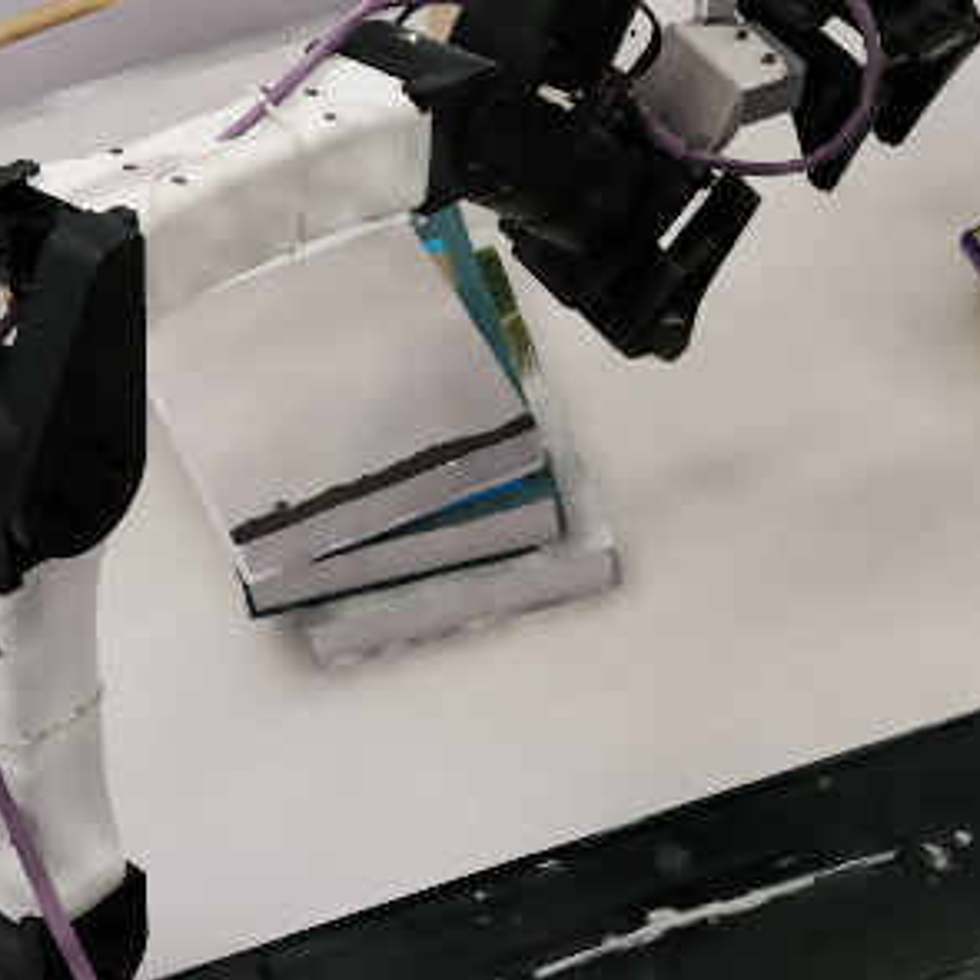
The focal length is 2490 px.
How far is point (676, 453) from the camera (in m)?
1.410
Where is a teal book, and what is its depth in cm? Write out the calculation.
Position in the image: (516, 526)
Edge pixels: (249, 610), (561, 496)
Apparent size = √((561 - 249)² + (610 - 496)²) = 332 px
Real size ≈ 17.5 cm
Distance = focal length · real size / apparent size = 2490 · 17.5 / 332 = 131.2 cm
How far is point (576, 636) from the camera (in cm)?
133.3
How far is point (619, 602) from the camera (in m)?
1.344
